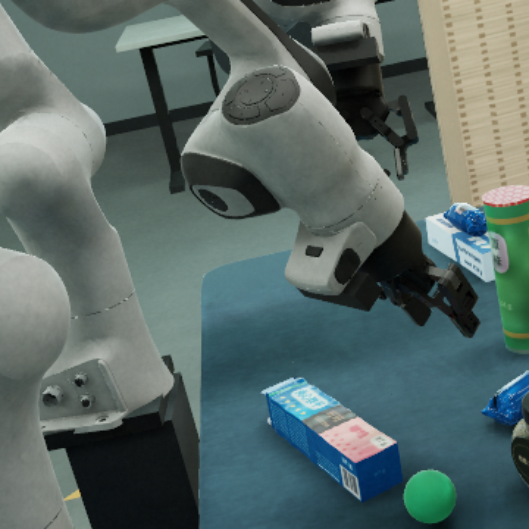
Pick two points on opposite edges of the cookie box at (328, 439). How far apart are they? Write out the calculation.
Real size ≈ 7.3 cm
Edge pixels: (311, 461), (352, 411)
Size in pixels = √((352 - 311)² + (461 - 411)²) = 65 px
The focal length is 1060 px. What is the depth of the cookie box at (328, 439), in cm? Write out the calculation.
Distance = focal length × real size / size in pixels = 1060 × 7.3 / 65 = 119.0 cm
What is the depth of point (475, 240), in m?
1.634
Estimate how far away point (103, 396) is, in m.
1.341
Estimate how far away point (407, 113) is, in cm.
134.2
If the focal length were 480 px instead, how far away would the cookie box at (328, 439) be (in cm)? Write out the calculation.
Distance = focal length × real size / size in pixels = 480 × 7.3 / 65 = 53.9 cm
